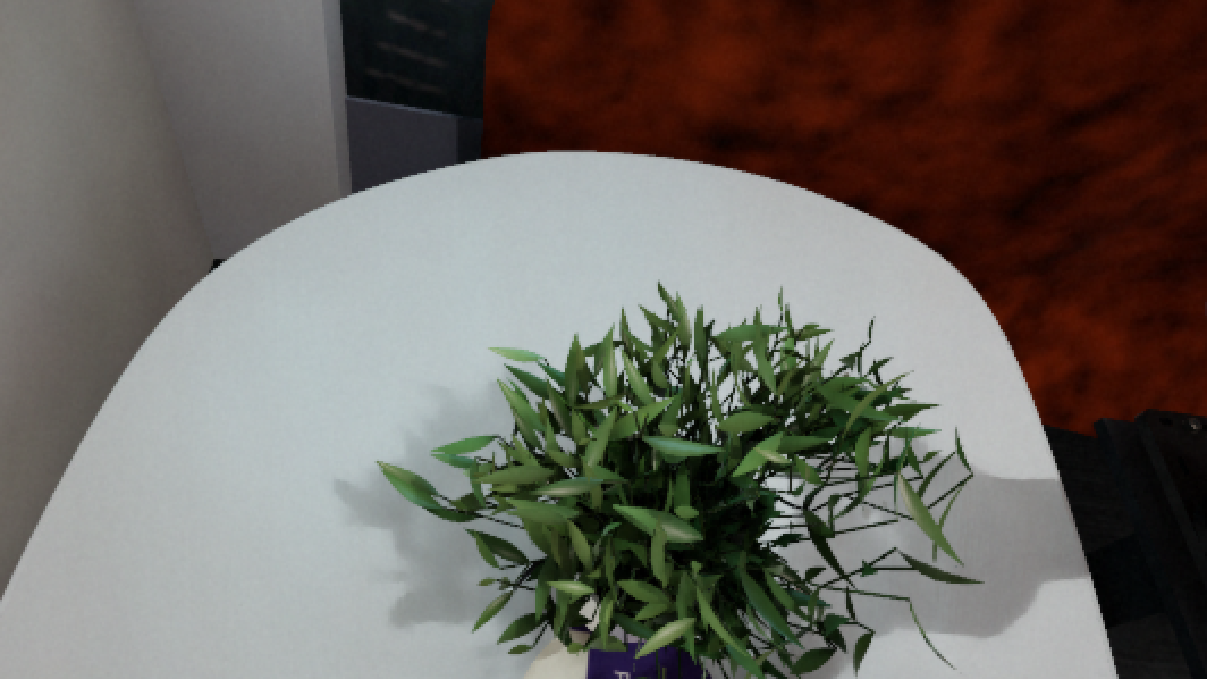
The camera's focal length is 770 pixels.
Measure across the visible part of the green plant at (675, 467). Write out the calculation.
True size ≈ 15.5 cm
Edges: (660, 284), (692, 660)
Size in pixels = √((692 − 660)² + (660 − 284)²) = 377 px
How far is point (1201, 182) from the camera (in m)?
0.744
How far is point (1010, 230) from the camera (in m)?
0.794
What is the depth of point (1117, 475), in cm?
59.2
